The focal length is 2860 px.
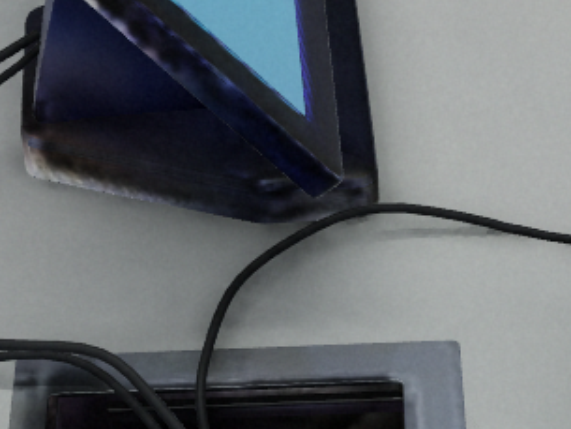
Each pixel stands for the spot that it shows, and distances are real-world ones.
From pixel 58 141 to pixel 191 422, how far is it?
0.455ft

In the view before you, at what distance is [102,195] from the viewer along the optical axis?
110.6cm

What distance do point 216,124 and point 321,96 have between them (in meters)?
0.07

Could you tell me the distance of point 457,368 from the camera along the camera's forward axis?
1.01 m

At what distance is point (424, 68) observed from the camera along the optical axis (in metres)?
1.16

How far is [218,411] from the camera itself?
3.328 ft

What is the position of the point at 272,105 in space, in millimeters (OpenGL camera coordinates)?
(-5, 38, -1006)

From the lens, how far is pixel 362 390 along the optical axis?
1.01 m

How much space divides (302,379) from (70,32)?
168 millimetres

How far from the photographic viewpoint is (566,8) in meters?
1.19

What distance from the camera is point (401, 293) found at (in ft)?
3.45

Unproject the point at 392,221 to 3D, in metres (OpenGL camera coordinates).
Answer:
(0.041, -0.003, -1.084)

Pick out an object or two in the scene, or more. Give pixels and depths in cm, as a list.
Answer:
- tablet screen (182, 60): 98.0 cm

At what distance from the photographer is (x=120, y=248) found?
1.08 metres

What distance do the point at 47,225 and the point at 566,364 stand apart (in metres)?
0.21
